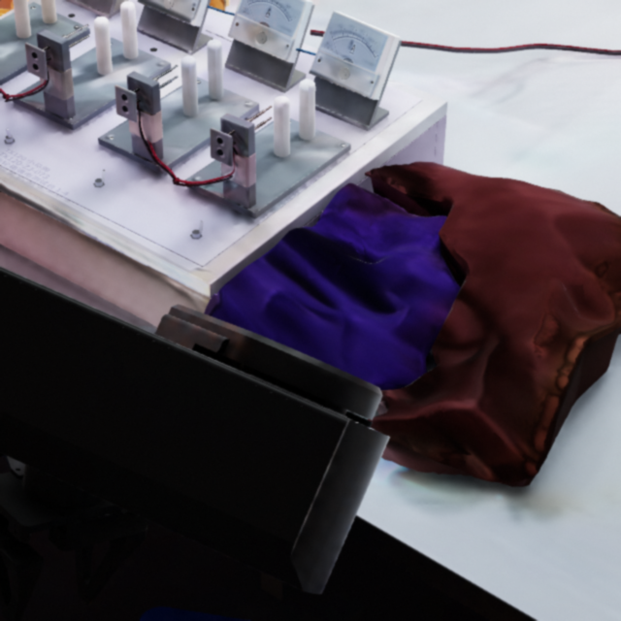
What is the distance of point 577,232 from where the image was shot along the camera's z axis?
132.0 cm

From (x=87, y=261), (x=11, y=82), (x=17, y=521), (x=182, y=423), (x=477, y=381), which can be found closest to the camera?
(x=182, y=423)

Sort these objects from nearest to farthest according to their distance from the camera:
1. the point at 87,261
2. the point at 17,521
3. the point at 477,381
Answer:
1. the point at 17,521
2. the point at 477,381
3. the point at 87,261

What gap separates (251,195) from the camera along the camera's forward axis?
1323mm

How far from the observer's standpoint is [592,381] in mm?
1291

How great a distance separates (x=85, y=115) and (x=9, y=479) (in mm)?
371

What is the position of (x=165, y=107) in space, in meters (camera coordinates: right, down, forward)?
(-0.120, -0.169, 1.438)

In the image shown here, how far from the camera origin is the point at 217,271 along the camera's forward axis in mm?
1285

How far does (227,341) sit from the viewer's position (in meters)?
0.865

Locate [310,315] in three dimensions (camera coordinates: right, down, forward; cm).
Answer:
(0.0, 0.4, 129.2)

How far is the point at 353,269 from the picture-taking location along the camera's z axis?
132.8cm

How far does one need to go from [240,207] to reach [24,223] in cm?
18.3

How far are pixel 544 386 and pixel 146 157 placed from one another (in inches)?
15.07

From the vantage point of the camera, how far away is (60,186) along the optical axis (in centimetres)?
136.3

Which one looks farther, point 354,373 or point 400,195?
point 400,195

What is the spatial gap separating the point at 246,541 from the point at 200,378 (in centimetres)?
8.1

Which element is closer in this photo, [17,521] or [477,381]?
[17,521]

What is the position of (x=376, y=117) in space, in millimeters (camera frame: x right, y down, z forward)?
(55, -159, 1427)

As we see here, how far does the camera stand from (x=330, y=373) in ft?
2.729

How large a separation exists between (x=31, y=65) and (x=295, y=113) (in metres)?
0.221

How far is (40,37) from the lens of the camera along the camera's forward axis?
138.7cm

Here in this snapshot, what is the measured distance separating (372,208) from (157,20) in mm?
301

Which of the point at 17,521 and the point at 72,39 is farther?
the point at 72,39
